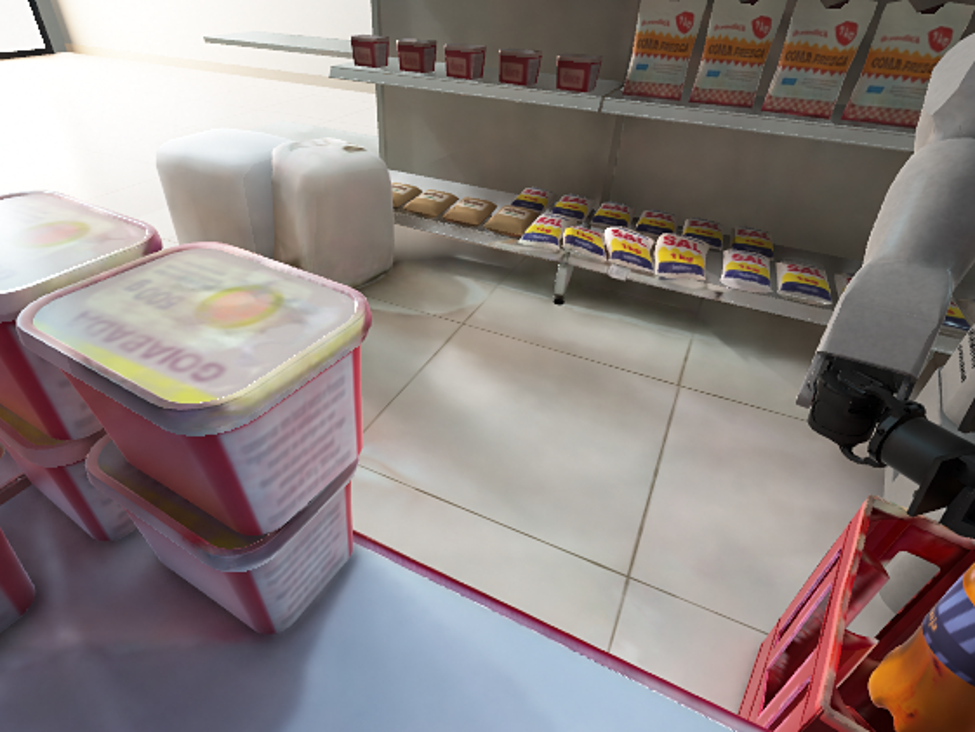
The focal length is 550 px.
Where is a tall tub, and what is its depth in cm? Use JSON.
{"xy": [214, 412], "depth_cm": 16.0}
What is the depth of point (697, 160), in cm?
167.1
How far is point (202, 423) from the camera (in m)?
0.160
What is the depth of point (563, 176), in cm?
188.7
